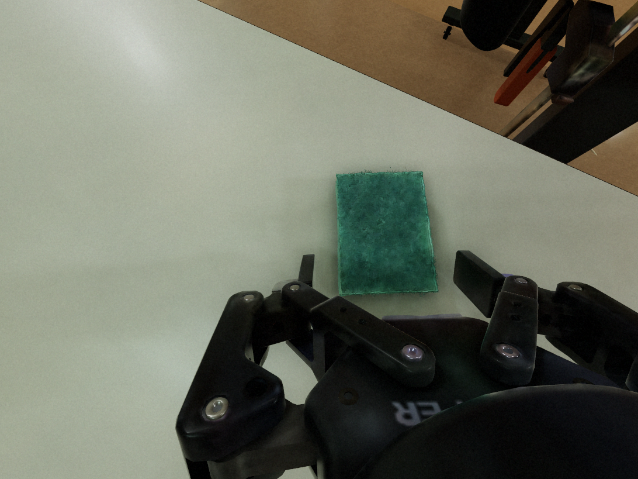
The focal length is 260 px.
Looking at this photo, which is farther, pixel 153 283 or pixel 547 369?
pixel 153 283

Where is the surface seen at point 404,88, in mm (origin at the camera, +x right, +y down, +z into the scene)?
(390, -688, 1125)

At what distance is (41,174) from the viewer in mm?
202

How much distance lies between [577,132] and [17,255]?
59.1 cm

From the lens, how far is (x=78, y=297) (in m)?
0.180

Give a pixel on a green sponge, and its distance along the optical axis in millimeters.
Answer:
[388,228], 166 millimeters

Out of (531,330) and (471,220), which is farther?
(471,220)

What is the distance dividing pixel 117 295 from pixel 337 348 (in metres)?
0.159

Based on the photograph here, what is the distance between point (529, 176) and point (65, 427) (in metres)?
0.346

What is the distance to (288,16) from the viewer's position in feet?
4.040

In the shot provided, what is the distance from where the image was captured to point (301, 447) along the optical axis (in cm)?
6.6

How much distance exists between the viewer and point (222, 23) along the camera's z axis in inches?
9.29

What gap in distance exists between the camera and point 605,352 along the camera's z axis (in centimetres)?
8.8

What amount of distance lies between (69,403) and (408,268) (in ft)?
0.703

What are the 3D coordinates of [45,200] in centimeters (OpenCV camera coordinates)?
(-19.4, -2.9, 19.7)

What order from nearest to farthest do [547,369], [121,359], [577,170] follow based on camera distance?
[547,369]
[121,359]
[577,170]

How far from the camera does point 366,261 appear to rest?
161 mm

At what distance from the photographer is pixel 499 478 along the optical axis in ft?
0.101
